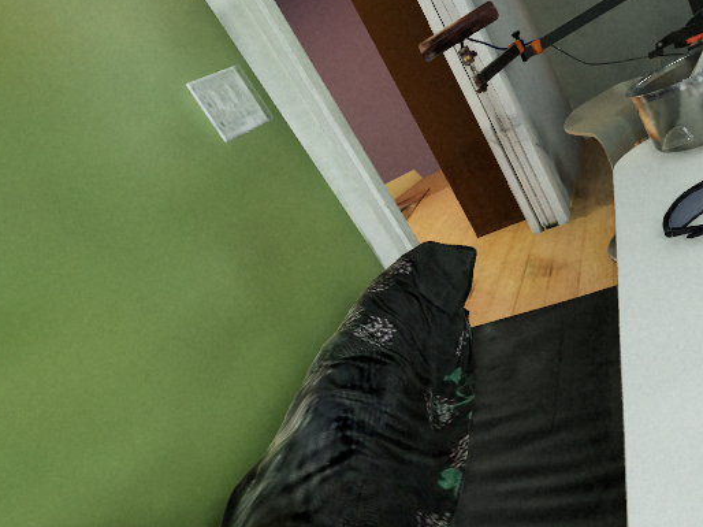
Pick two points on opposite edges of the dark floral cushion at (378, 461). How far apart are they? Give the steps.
True span ≈ 29.1 cm
Opposite edges: (284, 417), (459, 500)
Apparent span = √((459 - 284)² + (500 - 417)²) = 194 px
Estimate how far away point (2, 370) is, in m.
0.609
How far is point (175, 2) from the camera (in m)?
1.024
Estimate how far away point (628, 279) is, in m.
0.581
